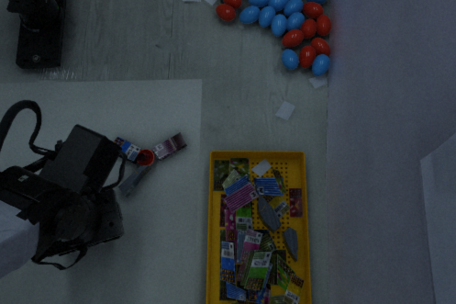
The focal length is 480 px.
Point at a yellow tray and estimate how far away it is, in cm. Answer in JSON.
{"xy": [296, 162], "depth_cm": 76.8}
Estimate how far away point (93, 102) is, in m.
0.805
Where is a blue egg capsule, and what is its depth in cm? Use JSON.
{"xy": [276, 3], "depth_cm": 85.5}
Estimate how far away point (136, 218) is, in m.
0.739
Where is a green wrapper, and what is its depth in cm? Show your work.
Pixel: (256, 266)
Edge pixels: (253, 289), (262, 251)
Apparent size = sqrt((262 - 253)^2 + (289 - 251)^2) = 39 px
True size ≈ 5.4 cm
Depth = focal length * true size / apparent size = 480 * 5.4 / 39 = 66.5 cm
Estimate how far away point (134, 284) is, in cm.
70.5
